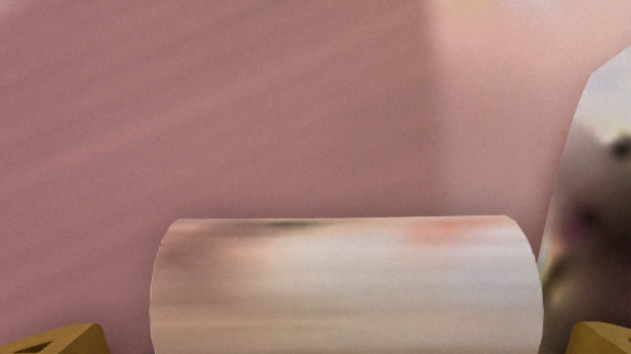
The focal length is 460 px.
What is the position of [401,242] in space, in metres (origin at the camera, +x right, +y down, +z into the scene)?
(0.015, 0.012, 0.082)

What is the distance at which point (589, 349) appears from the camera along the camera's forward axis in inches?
3.42

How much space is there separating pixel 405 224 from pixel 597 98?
0.243 ft

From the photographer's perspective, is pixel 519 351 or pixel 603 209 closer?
pixel 519 351

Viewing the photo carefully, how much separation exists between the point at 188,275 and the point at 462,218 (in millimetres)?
52

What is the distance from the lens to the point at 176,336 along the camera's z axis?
7.8cm

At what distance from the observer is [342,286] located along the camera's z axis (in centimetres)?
7.8

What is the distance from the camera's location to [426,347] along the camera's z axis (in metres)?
0.08

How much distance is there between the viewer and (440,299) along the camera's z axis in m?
0.08

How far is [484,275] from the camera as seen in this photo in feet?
0.25

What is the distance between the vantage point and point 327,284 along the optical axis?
0.08 m

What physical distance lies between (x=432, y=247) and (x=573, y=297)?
0.149 feet

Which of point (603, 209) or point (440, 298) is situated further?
point (603, 209)

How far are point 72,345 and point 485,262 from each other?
7.5cm

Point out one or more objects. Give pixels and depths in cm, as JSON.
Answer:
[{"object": "fat reed tube", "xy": [411, 269], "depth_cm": 7.8}]

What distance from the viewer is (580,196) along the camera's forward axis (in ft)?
0.37

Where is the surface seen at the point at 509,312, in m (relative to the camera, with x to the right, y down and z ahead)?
(0.032, 0.022, 0.076)

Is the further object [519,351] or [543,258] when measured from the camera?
[543,258]
